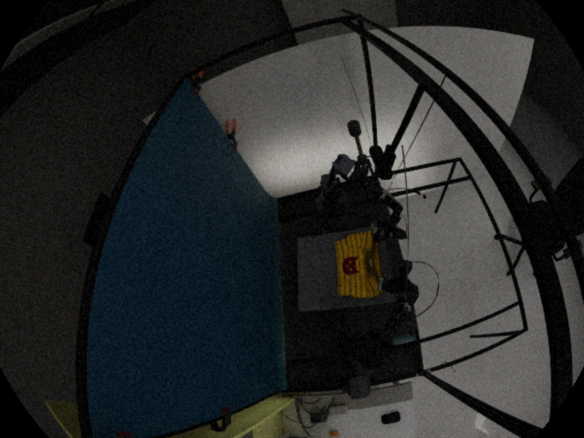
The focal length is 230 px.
Which is at less depth: the spot at pixel (326, 22) or the board near (321, 282)? Reply in plain English.
The spot at pixel (326, 22), I think.
Check whether the spot at pixel (184, 171) lies at a greater depth than the spot at pixel (153, 157). (Y/N)
Y.
Tell me if the spot at pixel (175, 169) is nearer to the camera than 60 inches. (Y/N)
Y.
I want the one farther from the camera, the spot at pixel (365, 283) or the spot at pixel (258, 203). Reply in plain English.
I'd go with the spot at pixel (258, 203).
What depth would a depth sensor at the camera report for the spot at pixel (168, 171)? Report lengths in inches. Reply in plain English.
The spot at pixel (168, 171) sits about 23.9 inches away.
